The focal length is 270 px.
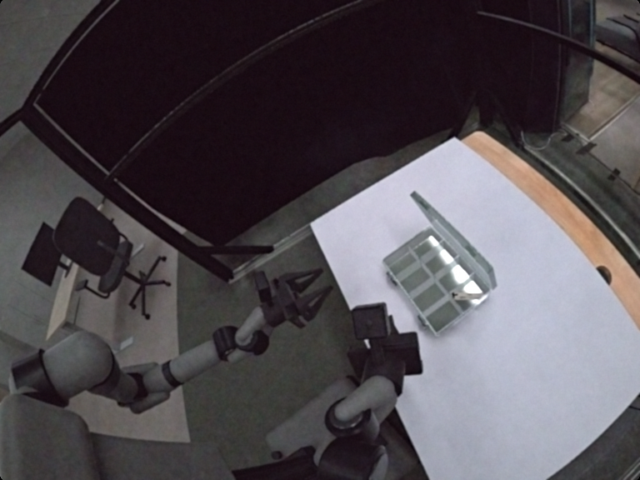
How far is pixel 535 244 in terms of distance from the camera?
1.490 ft

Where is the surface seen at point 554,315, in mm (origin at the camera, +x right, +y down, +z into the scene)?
(442, 142, 370)

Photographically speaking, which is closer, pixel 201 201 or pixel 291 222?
pixel 201 201

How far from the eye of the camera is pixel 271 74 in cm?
116.5

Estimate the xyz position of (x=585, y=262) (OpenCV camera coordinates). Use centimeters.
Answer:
(54.7, 4.7, 37.5)

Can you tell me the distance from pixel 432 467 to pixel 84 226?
2277 mm

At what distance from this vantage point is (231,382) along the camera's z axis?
1371 mm

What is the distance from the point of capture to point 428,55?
4.130 feet

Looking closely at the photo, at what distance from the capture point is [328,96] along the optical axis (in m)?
1.344

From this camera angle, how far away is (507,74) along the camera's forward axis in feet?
3.663

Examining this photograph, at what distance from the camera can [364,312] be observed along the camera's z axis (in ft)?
1.038

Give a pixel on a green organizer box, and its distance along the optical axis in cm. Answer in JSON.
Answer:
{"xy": [426, 269], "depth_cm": 53.0}

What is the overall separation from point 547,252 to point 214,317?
179.0cm

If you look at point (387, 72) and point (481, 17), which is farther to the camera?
point (387, 72)

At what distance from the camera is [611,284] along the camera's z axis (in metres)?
0.335

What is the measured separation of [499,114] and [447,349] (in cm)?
154.4

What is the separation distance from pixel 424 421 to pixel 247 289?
144.7 cm

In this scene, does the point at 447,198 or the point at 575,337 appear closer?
the point at 575,337
